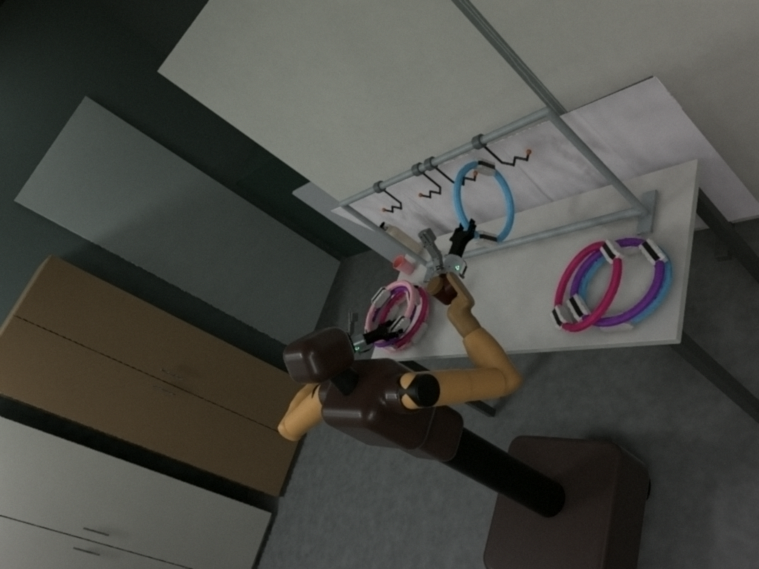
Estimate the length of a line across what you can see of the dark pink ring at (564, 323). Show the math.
Actual size ≈ 28.8 cm
Opposite edges: (565, 331), (611, 239)
Apparent size = sqrt((611 - 565)^2 + (331 - 239)^2) = 103 px
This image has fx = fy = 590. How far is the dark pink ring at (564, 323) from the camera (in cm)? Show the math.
Depth = focal length * actual size / apparent size = 590 * 28.8 / 103 = 165.0 cm
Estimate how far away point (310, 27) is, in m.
2.12
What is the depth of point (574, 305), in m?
1.70
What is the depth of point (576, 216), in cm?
198.0
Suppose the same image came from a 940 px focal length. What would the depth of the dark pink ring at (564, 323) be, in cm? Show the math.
Depth = focal length * actual size / apparent size = 940 * 28.8 / 103 = 262.8 cm
